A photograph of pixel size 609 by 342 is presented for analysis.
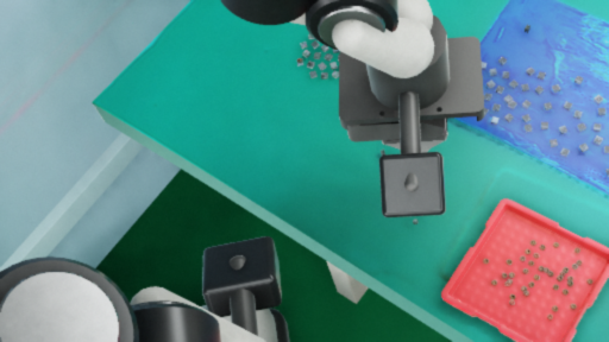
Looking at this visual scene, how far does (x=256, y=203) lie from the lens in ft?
2.804

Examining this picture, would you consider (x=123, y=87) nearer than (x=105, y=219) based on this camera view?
Yes

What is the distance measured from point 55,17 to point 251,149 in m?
0.569

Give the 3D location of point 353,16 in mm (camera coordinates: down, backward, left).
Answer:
(-94, -582, -30)

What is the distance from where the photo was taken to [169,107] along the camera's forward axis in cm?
88.0

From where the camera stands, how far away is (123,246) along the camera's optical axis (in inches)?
66.21

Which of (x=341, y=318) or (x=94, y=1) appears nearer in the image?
(x=94, y=1)

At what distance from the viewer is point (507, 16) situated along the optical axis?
0.865m

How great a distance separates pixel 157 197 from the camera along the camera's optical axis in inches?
67.65

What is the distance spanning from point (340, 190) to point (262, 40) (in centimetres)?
18.0

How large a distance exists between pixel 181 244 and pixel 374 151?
2.946ft

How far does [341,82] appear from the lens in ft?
2.283

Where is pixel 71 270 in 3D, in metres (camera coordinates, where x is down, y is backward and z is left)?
(0.039, -0.376, 0.091)

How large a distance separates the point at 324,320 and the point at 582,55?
825 millimetres

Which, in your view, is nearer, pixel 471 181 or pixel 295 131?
pixel 471 181

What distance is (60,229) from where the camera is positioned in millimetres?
1500

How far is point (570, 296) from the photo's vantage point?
728 millimetres
